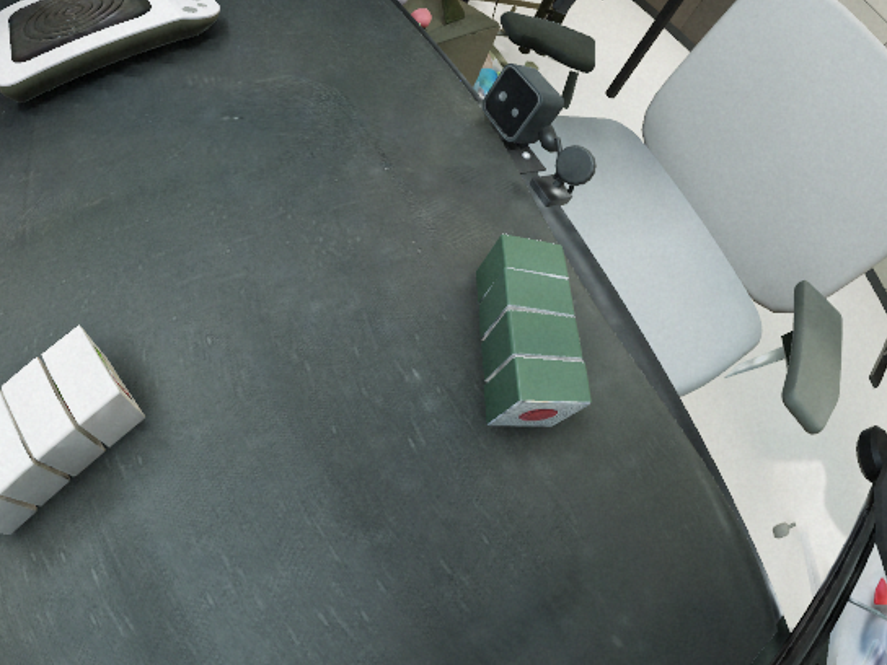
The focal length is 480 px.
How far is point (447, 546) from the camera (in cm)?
19.9
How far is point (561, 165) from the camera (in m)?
0.30
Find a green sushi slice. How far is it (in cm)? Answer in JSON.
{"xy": [503, 341], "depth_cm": 21.8}
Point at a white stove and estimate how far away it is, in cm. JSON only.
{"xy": [75, 20], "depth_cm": 22.0}
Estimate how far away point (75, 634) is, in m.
0.13
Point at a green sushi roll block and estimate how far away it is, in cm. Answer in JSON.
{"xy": [533, 383], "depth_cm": 20.2}
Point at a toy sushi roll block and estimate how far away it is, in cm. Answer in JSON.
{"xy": [95, 395], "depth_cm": 14.3}
